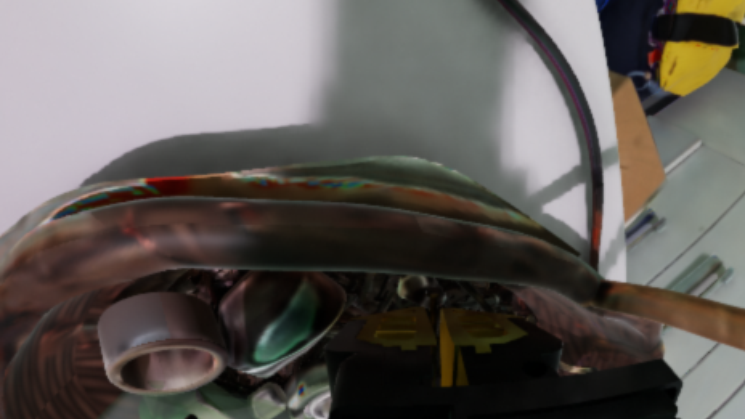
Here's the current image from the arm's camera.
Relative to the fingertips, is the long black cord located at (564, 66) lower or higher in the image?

higher

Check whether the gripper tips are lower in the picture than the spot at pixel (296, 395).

no

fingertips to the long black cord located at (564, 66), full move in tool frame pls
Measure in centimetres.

4.8 to the right, then 9.8 up, then 0.6 forward

